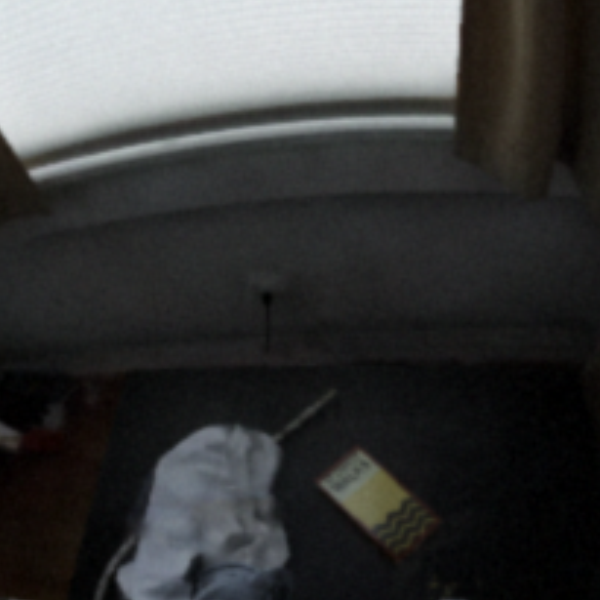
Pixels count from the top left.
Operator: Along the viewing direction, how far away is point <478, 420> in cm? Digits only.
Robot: 88.8
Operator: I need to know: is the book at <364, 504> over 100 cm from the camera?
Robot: no
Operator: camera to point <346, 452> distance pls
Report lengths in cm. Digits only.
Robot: 85.1
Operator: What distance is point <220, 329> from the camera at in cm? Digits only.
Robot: 146.8
